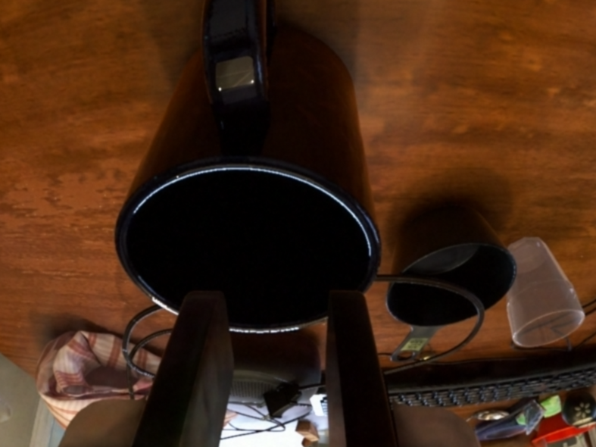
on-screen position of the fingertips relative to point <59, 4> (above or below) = below
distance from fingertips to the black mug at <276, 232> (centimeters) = 10.6
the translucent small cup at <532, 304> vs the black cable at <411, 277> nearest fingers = black cable
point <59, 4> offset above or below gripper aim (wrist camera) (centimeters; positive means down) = -8.0
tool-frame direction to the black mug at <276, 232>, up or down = down
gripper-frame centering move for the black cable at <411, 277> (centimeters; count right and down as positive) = 6.5, 7.0
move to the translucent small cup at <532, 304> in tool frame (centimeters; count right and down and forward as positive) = 14.5, 8.5, 11.9
